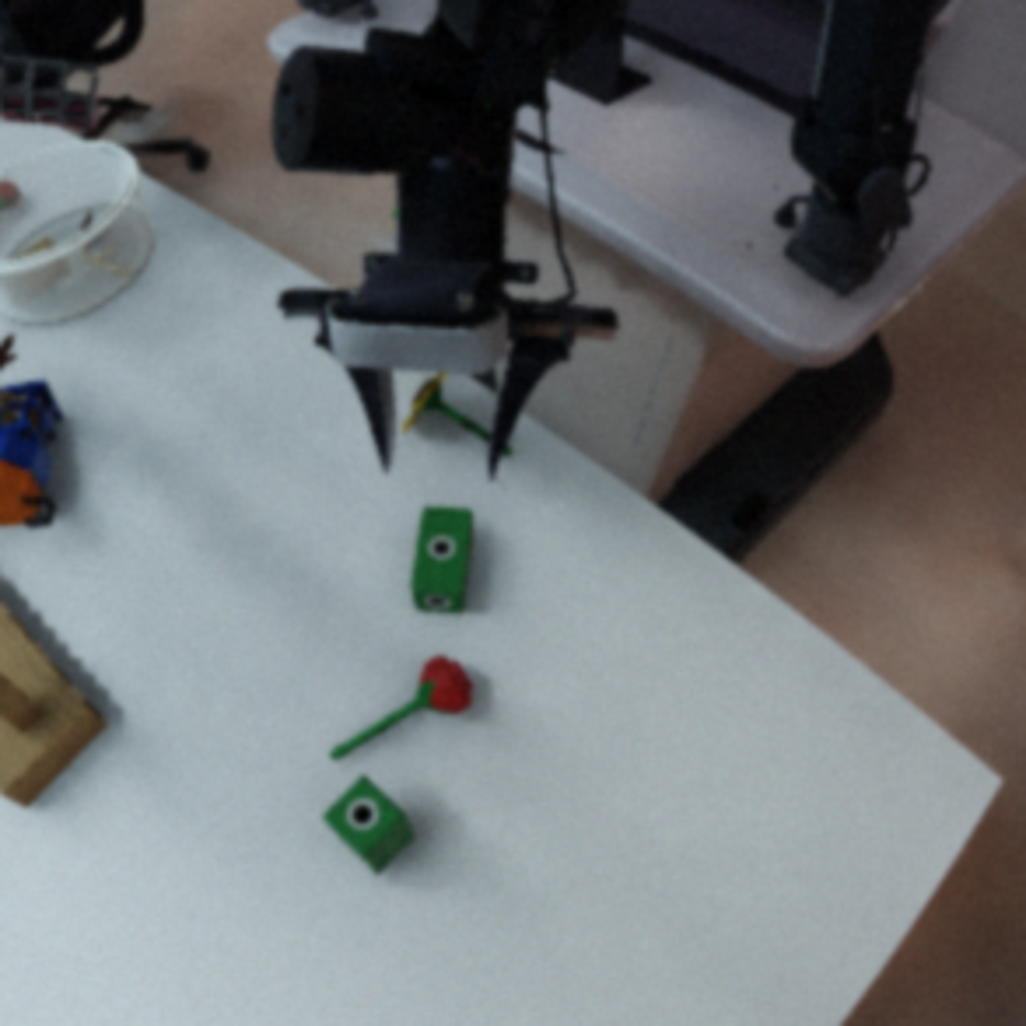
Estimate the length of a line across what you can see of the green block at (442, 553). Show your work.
Real size ~ 5.8 cm
Edges: (436, 611), (448, 508)
Size in pixels = sqrt((448 - 436)**2 + (611 - 508)**2) = 104 px
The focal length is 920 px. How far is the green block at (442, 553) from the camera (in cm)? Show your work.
Distance from the camera = focal length * real size / size in pixels = 920 * 5.8 / 104 = 51.3 cm
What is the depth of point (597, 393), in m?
1.109
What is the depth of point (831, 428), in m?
1.294
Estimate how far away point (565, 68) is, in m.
0.741
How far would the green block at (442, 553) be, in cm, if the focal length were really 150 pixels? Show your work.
Distance from the camera = focal length * real size / size in pixels = 150 * 5.8 / 104 = 8.4 cm
